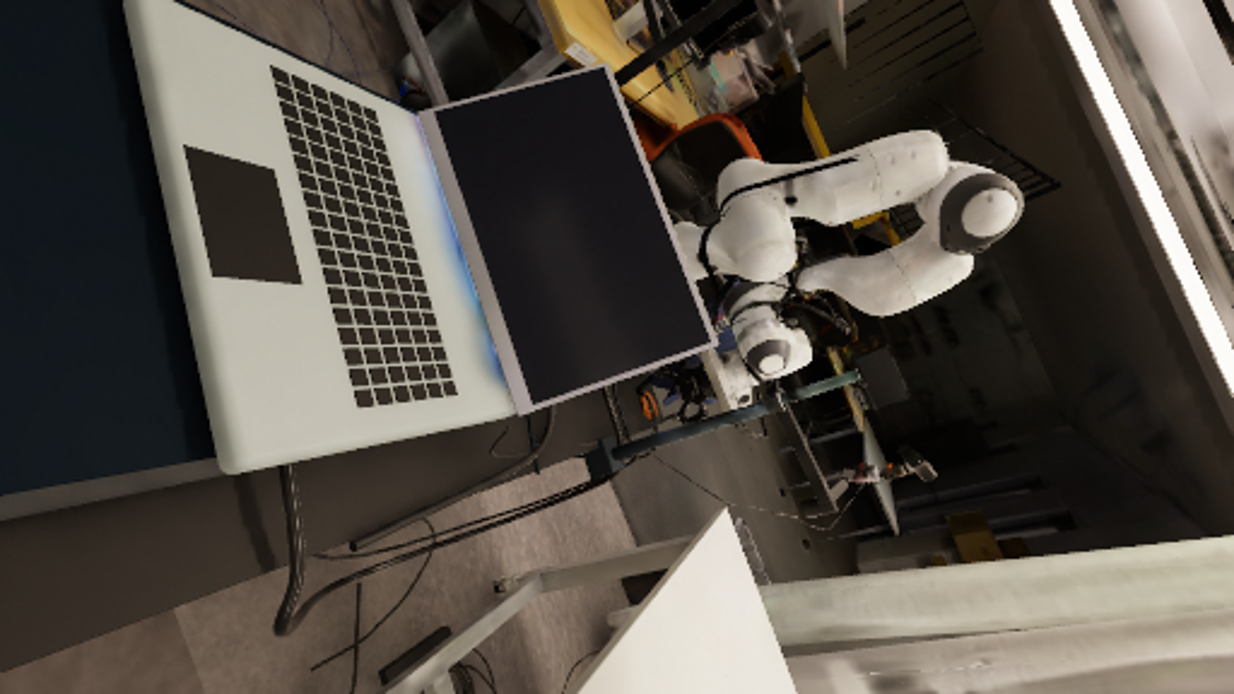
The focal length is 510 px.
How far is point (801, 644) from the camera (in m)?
1.518
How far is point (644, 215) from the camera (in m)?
0.637
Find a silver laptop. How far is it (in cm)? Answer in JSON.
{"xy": [524, 237], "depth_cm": 61.9}
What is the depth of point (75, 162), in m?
0.351
